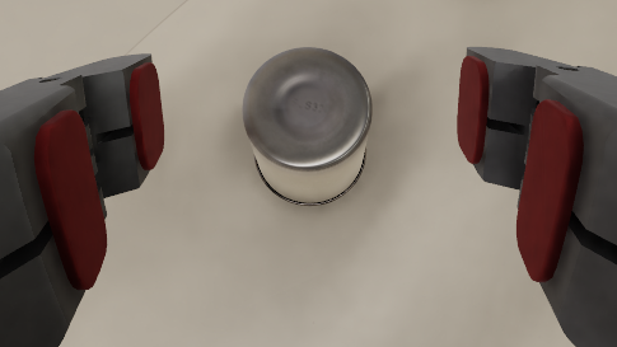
**Can you estimate how wide the silver cup near <314, 92> actually is?**
4.4 centimetres.

**Distance of the silver cup near <314, 92> from the lens?**
14.9 centimetres.

